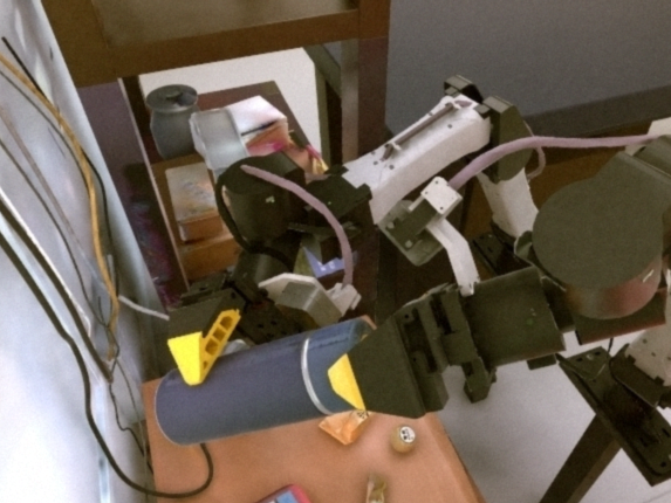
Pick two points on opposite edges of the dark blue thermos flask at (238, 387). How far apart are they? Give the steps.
True size ≈ 6.3 cm
Opposite edges: (231, 353), (249, 432)
Apparent size = √((249 - 231)² + (432 - 353)²) = 81 px
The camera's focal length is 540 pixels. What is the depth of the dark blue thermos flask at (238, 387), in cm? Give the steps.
Distance = focal length × true size / apparent size = 540 × 6.3 / 81 = 42.0 cm
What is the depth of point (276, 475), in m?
0.738
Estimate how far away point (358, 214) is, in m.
0.570
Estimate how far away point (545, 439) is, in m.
1.239
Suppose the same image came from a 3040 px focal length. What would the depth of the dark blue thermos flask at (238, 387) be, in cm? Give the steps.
Distance = focal length × true size / apparent size = 3040 × 6.3 / 81 = 236.4 cm
